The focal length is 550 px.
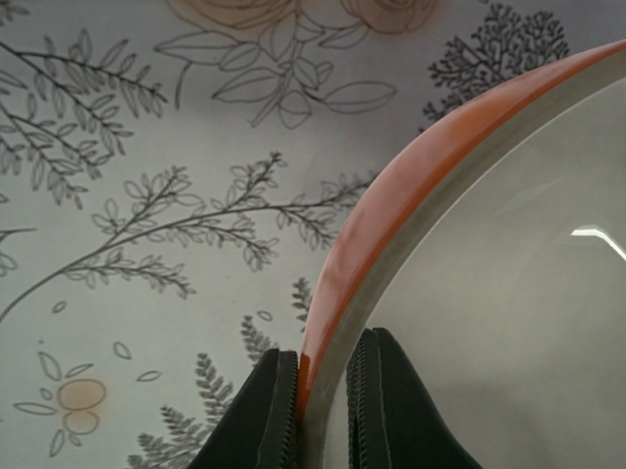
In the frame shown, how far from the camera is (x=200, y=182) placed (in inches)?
5.75

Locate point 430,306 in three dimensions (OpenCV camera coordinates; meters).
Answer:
(0.028, 0.017, 0.131)

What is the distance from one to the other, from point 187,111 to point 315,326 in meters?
0.083

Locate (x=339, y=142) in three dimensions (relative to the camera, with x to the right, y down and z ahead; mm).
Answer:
(7, -25, 153)

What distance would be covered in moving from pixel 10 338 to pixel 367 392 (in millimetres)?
117

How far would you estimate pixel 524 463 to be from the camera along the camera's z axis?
133 millimetres

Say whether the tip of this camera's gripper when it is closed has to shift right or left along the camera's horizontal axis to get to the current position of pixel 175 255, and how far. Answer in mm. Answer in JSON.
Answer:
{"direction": "left", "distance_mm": 38}

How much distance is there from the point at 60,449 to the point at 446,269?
4.96 inches

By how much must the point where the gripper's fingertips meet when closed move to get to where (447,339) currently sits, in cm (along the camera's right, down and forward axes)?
(3.3, 0.0, 4.0)

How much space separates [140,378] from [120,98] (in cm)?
8.2

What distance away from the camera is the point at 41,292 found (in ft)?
0.476

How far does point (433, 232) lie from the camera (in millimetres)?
121

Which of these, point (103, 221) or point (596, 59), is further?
point (103, 221)

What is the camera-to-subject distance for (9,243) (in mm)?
138

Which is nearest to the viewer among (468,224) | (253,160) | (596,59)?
(596,59)

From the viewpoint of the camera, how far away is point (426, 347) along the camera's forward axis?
13.3 centimetres

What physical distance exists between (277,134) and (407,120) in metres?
0.038

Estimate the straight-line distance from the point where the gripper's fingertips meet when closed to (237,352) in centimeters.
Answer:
8.0

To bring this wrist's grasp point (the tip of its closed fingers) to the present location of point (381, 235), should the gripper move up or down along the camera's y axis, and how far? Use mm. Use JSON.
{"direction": "up", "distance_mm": 25}

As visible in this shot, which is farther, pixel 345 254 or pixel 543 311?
pixel 543 311

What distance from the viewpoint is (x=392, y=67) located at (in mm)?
149

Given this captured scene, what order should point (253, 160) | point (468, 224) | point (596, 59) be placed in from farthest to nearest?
1. point (253, 160)
2. point (468, 224)
3. point (596, 59)

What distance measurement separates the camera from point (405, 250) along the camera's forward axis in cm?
6.3

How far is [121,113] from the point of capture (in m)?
0.134

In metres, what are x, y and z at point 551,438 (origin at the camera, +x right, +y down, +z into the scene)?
(0.059, 0.050, 0.136)

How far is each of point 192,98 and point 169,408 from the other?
0.095 m

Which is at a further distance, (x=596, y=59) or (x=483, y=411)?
(x=483, y=411)
